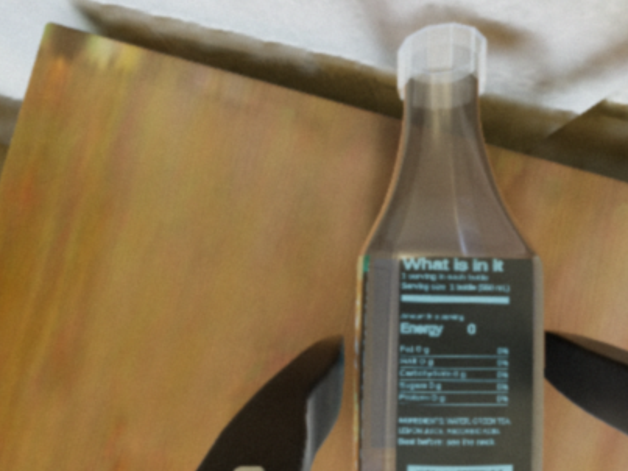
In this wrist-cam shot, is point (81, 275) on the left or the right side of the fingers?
Left!
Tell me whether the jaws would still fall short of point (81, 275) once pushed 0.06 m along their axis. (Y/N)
N
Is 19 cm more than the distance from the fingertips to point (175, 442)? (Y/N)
Y
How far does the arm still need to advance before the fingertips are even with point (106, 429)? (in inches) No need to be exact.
It's 1 in.
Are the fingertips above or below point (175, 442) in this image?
In the image, the fingertips are above point (175, 442).
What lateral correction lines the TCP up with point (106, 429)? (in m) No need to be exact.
Estimate: 0.16 m to the left.
